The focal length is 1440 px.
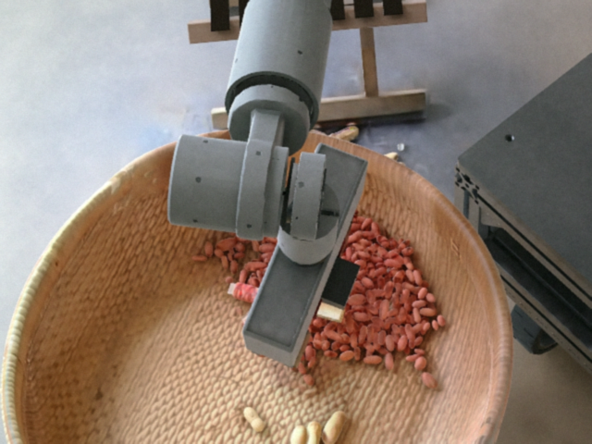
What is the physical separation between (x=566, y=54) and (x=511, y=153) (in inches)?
23.90

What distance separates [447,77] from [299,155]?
2.018 feet

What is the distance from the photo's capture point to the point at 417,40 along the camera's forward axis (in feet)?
6.925

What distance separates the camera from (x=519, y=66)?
2073 mm

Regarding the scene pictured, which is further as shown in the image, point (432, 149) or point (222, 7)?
point (432, 149)

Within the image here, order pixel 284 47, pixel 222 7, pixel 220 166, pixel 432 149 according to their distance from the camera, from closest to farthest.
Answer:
pixel 220 166, pixel 284 47, pixel 222 7, pixel 432 149

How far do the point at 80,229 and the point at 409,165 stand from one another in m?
0.651

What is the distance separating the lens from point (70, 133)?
207.9cm

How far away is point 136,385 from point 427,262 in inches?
12.97

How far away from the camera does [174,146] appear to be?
4.908 feet

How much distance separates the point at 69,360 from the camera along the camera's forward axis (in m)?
1.494

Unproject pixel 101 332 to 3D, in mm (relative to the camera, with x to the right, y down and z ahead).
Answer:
(-206, 117, 1523)

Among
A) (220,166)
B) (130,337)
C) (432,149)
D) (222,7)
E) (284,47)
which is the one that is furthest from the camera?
(432,149)

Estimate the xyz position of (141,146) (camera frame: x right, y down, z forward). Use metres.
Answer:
(-0.221, -0.108, 2.058)

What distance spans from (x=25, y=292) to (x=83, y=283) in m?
0.092

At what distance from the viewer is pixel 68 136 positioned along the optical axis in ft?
6.813

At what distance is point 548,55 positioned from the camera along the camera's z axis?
6.820ft

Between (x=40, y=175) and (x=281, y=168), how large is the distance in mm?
1099

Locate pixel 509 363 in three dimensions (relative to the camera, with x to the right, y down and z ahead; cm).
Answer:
(20.1, 13.3, 135.8)

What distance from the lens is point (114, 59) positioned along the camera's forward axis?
2138 millimetres

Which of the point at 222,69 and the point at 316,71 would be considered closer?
the point at 316,71

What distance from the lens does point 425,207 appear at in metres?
1.468
